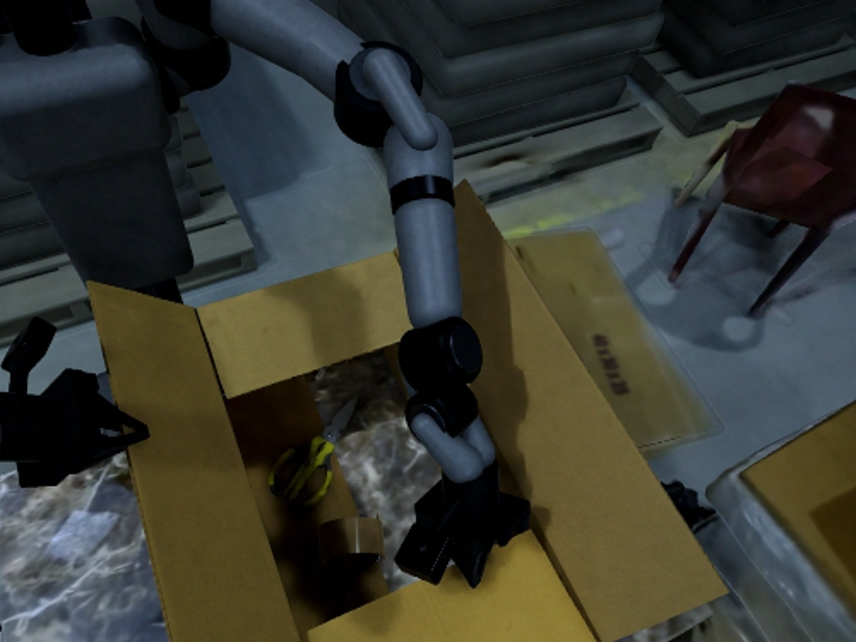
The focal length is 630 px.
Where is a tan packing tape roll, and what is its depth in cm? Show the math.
Pixel: (356, 533)
Opposite edges: (318, 545), (383, 538)
Apparent size = √((383 - 318)² + (545 - 538)²) = 65 px
Physical size ≈ 8.8 cm
Distance = focal length × physical size / apparent size = 630 × 8.8 / 65 = 85.3 cm
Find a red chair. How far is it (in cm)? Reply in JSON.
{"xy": [817, 156], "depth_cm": 171.9}
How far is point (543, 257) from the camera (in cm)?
223.2
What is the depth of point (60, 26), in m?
0.655
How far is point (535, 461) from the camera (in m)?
0.711
